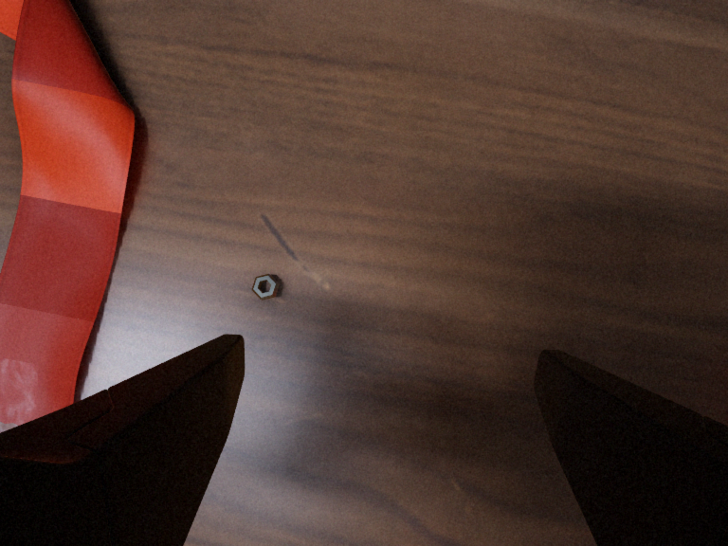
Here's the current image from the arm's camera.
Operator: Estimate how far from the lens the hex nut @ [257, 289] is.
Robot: ~174 mm
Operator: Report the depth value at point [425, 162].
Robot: ~186 mm
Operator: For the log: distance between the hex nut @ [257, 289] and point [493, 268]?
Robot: ~89 mm
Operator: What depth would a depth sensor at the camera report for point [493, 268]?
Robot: ~181 mm
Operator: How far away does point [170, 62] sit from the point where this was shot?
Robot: ~189 mm
